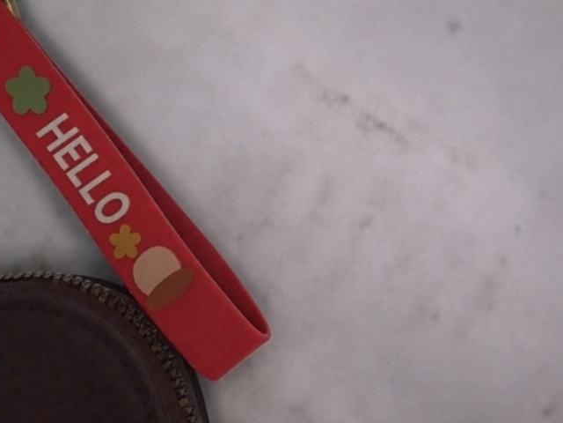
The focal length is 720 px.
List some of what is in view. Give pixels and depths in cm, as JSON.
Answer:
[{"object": "mushroom keychain", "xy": [25, 98], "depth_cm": 16.9}]

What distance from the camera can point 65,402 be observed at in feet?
0.521

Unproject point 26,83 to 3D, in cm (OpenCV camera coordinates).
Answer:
(-5.9, -3.0, 16.9)

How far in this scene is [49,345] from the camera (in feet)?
0.521

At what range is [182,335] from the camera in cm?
16.2

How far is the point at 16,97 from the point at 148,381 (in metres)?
0.072

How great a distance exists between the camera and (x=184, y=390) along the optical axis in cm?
16.9

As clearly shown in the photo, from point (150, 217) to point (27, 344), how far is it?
3.8 centimetres

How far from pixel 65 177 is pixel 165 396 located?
0.055m

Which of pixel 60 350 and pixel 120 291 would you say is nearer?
pixel 60 350

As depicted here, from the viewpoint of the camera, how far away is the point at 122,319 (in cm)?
16.4

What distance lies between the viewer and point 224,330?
0.161 m

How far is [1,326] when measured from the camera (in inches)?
6.31

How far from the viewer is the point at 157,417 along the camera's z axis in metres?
0.156

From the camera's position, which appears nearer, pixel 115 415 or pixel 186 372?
pixel 115 415

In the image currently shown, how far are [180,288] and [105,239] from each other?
0.021 metres

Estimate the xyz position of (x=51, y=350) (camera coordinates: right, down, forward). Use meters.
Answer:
(-0.050, 0.030, 0.159)
